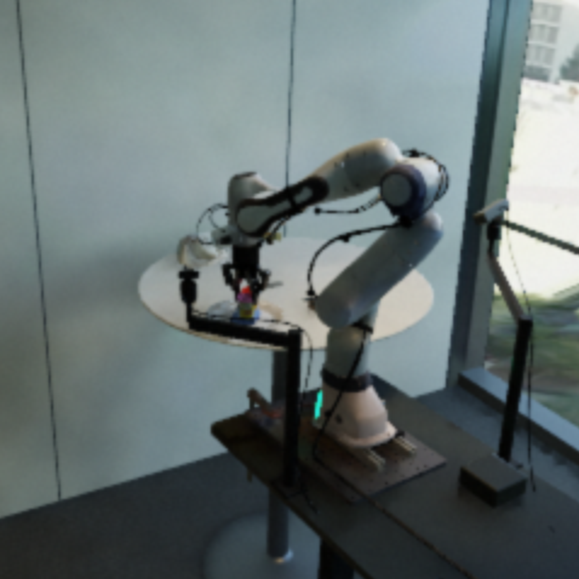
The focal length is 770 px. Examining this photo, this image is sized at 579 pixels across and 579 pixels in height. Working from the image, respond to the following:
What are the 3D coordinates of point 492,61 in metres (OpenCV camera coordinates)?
(0.918, -1.026, 3.401)

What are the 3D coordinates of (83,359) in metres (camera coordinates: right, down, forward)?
(-0.775, 0.264, 2.917)

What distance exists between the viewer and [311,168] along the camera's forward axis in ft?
10.235

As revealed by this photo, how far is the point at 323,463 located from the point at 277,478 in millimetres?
117

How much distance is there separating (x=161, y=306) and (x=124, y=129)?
0.796m

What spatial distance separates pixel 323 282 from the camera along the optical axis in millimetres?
2423

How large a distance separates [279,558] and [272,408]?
3.194 ft

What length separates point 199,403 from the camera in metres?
3.261

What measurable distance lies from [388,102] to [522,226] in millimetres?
904

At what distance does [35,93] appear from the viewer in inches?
97.92

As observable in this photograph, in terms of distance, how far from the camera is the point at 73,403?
2.963m

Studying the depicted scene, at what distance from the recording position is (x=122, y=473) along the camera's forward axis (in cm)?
319.1

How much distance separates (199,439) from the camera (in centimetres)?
333.0

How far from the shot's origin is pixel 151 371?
3086 millimetres

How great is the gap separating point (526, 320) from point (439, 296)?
205.2cm

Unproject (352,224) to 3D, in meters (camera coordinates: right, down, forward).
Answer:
(0.277, -0.286, 3.329)

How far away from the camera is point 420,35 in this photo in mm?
3154
